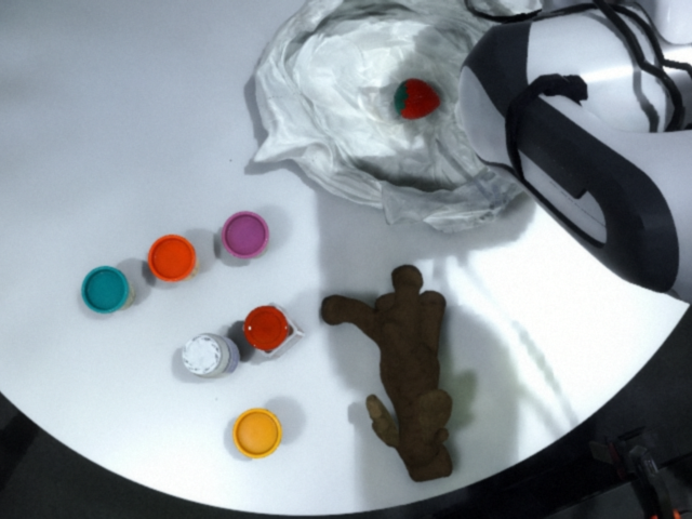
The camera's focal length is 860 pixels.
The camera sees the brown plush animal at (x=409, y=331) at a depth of 855 millimetres.
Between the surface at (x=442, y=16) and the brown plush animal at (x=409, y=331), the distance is 356 millimetres.
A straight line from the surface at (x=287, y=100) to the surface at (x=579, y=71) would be 453 millimetres long.
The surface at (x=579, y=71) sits 517 millimetres from the camera.
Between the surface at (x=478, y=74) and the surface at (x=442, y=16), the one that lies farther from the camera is the surface at (x=442, y=16).
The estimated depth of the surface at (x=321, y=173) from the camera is 921 millimetres.
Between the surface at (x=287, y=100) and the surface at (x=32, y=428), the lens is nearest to the surface at (x=287, y=100).
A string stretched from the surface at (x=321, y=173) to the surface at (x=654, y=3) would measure 461 millimetres.
